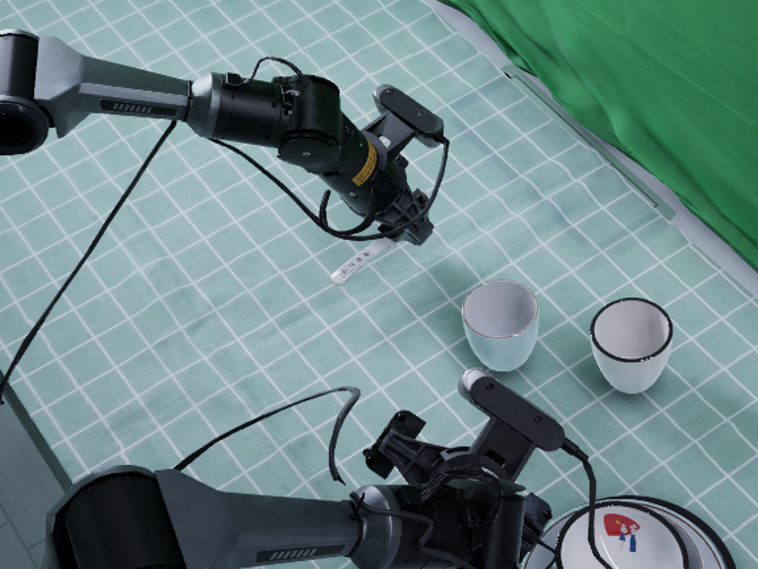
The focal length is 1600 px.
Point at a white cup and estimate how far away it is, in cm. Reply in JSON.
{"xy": [627, 349], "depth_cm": 153.8}
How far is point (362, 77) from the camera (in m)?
1.829
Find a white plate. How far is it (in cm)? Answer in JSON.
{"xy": [709, 532], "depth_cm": 139.3}
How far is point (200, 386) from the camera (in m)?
1.557
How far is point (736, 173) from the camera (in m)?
1.567
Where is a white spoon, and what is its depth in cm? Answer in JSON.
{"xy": [350, 266], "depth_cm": 157.2}
